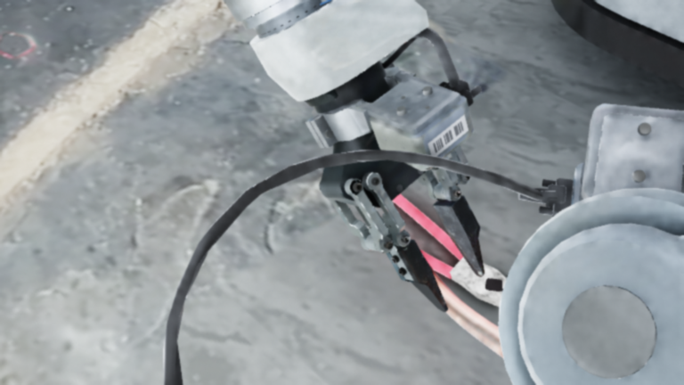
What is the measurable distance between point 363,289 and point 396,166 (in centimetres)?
24.0

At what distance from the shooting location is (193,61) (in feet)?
3.058

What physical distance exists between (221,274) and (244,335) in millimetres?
72

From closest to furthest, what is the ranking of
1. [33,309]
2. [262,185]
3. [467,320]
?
[262,185] < [467,320] < [33,309]

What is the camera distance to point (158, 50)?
3.125ft

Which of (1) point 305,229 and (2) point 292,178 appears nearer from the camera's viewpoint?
(2) point 292,178

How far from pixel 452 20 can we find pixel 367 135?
0.517m

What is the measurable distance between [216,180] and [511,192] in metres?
0.297

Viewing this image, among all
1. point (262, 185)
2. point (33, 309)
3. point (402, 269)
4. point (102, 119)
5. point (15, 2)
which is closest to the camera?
point (262, 185)

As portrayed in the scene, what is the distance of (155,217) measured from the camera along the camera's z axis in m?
0.776

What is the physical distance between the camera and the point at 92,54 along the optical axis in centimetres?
96.0

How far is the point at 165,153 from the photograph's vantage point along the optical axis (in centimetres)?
83.4

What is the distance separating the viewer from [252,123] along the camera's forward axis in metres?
0.851

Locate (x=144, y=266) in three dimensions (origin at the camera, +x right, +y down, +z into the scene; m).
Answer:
(-0.187, 0.071, 0.737)

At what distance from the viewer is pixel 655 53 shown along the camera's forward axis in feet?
2.437

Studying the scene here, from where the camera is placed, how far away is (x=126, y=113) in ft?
2.896

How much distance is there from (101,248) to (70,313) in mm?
74

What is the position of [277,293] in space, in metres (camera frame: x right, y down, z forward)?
(-0.058, 0.091, 0.703)

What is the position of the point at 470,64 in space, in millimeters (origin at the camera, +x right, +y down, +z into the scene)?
(145, -144, 879)

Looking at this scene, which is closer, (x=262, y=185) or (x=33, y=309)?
(x=262, y=185)

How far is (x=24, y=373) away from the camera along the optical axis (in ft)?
2.213

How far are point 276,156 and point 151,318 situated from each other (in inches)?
8.52
